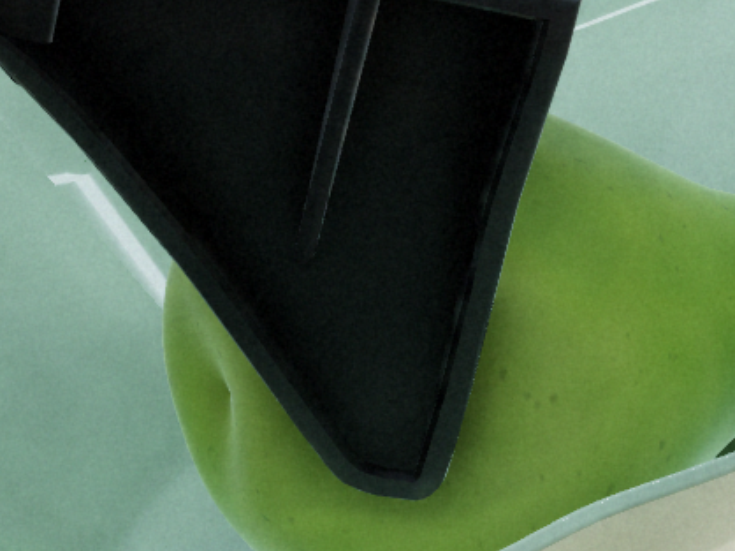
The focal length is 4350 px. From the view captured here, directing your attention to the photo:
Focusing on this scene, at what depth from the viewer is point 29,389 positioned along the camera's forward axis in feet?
2.162

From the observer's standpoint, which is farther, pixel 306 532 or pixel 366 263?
pixel 306 532

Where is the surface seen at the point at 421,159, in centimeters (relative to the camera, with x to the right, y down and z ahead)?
(0.6, -1.4, 51.8)

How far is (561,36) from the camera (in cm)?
48.9

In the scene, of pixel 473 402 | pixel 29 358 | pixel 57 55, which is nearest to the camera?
pixel 57 55

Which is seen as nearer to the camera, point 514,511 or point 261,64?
point 261,64

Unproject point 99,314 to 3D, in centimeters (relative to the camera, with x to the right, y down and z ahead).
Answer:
(-4.1, 0.6, 67.2)

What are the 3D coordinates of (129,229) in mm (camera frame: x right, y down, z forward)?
(-37, -7, 681)

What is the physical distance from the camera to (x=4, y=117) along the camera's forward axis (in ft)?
2.261

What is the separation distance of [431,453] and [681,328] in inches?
2.00

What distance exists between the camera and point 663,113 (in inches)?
26.25

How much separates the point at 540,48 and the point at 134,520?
0.578 feet

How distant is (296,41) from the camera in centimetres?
51.1

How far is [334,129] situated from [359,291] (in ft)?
0.092

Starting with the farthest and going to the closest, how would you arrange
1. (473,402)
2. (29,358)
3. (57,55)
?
(29,358)
(473,402)
(57,55)

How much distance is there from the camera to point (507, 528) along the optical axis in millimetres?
555

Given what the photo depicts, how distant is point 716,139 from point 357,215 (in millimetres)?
148

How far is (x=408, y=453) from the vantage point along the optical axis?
53.7cm

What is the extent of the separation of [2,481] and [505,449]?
0.118 m

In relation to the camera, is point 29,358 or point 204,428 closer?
point 204,428

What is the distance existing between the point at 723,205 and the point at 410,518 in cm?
7.0

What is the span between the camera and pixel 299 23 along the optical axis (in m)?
0.510

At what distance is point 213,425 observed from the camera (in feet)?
1.899
